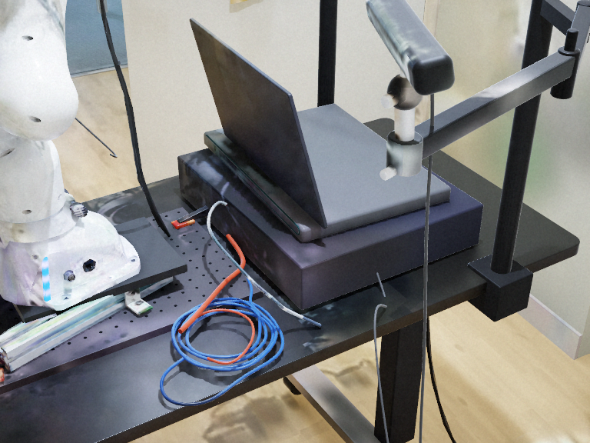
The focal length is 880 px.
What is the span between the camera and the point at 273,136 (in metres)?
1.444

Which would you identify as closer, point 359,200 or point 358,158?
point 359,200

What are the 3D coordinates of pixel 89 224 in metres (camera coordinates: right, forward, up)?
(-0.317, 1.359, -0.005)

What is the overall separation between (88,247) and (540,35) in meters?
0.742

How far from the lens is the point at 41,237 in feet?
4.236

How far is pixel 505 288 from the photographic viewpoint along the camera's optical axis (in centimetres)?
148.6

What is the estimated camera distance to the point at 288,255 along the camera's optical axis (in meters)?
1.405

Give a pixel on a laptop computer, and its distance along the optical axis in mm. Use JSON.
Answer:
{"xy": [333, 169], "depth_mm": 1586}

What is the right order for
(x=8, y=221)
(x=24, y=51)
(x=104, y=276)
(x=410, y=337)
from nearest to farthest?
1. (x=24, y=51)
2. (x=8, y=221)
3. (x=104, y=276)
4. (x=410, y=337)

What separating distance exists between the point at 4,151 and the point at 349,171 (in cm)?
61.1

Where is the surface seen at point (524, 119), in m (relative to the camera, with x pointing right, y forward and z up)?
(0.352, 1.351, 0.156)

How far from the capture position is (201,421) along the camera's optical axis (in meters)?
2.331

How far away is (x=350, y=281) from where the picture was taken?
1450mm

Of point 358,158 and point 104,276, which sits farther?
point 358,158

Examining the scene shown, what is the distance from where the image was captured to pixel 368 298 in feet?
4.790

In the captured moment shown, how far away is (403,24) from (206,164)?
3.160 feet

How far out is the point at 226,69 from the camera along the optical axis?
5.005ft

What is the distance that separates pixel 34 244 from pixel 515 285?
0.790 meters
